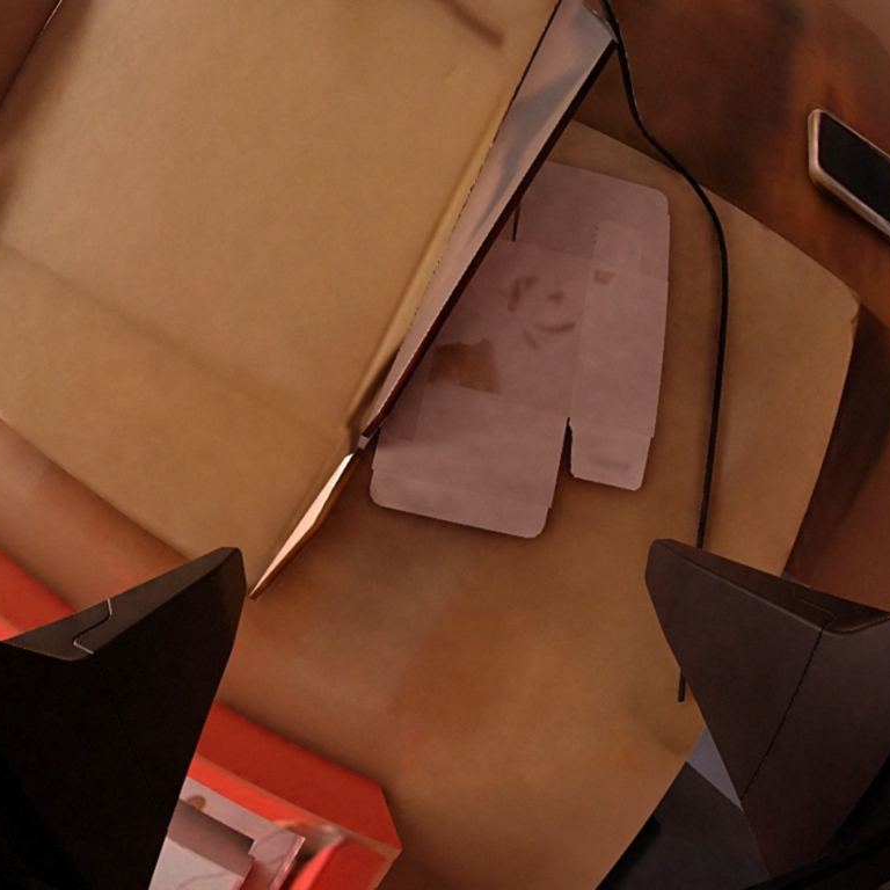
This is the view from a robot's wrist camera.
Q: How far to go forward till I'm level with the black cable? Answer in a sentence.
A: That'd be 14.5 centimetres.
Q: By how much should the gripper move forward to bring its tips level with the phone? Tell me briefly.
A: Roughly 19.6 centimetres.
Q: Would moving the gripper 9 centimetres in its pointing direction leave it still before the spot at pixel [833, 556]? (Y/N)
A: Y
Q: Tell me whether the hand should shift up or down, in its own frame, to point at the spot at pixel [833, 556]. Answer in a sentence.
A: You'd move down.
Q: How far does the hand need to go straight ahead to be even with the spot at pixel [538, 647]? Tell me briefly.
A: Close to 9.7 centimetres.
